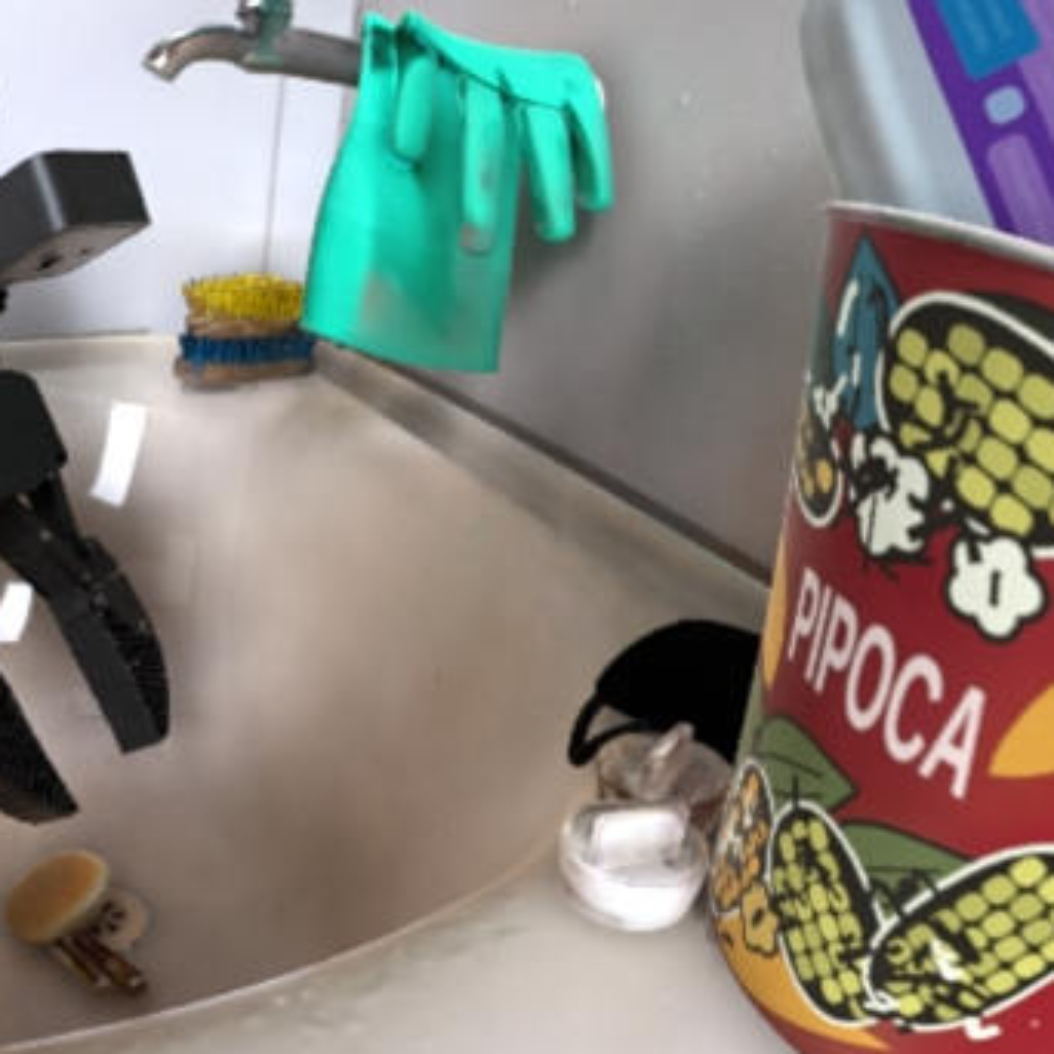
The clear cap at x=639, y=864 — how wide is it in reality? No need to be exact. 4 centimetres
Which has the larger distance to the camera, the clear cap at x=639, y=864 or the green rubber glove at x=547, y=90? The green rubber glove
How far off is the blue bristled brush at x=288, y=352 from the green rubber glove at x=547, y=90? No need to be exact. 35 centimetres
